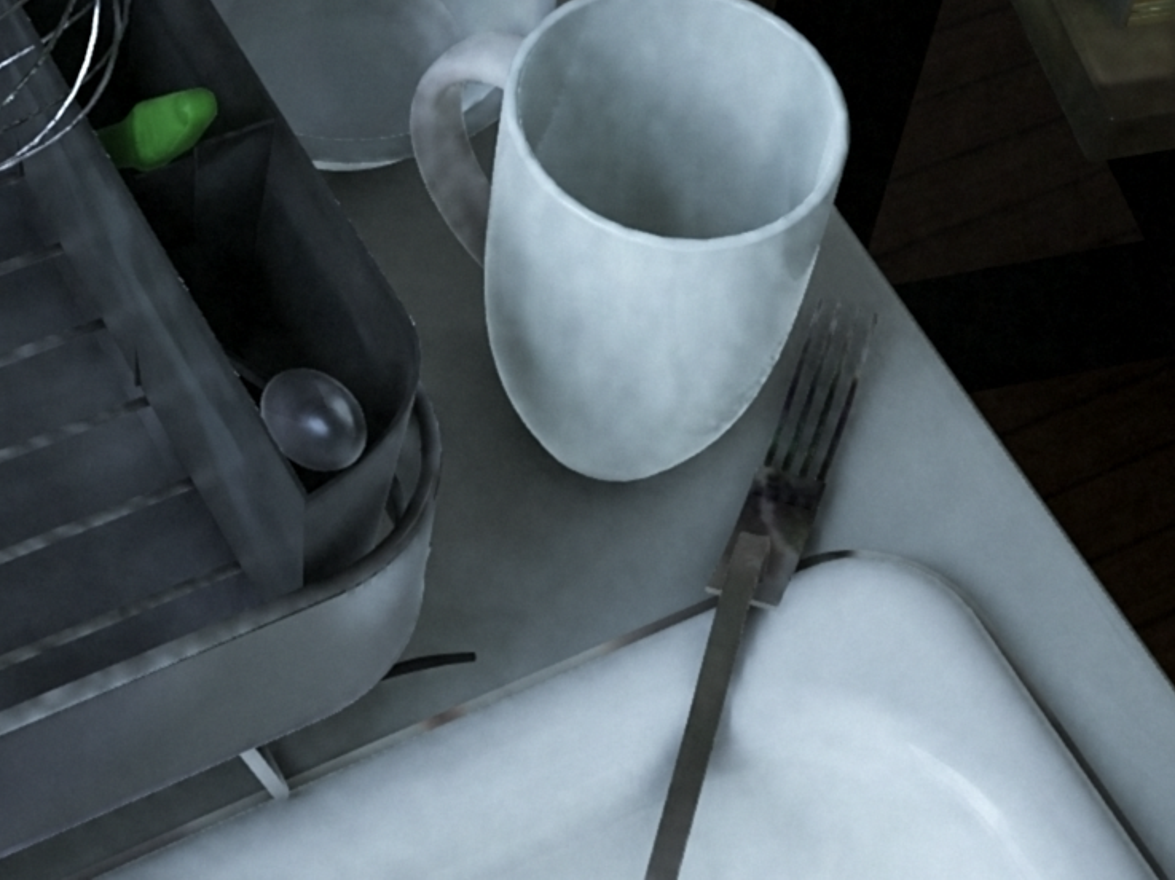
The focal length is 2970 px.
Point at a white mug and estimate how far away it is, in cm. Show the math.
Pixel: (683, 294)
Endpoints: (484, 285), (847, 144)
Size in the image = √((847 - 484)² + (285 - 144)²) = 389 px
Physical size ≈ 11.4 cm
Distance from the camera = focal length · physical size / size in the image = 2970 · 11.4 / 389 = 87.0 cm
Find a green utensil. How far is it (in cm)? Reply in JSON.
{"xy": [160, 118], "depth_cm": 75.4}
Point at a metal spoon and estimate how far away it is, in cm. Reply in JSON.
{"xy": [300, 428], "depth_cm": 70.5}
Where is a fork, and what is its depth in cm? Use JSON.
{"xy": [772, 515], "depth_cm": 90.9}
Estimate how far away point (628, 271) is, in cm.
79.4
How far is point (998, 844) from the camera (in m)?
0.842
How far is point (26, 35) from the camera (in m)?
0.794
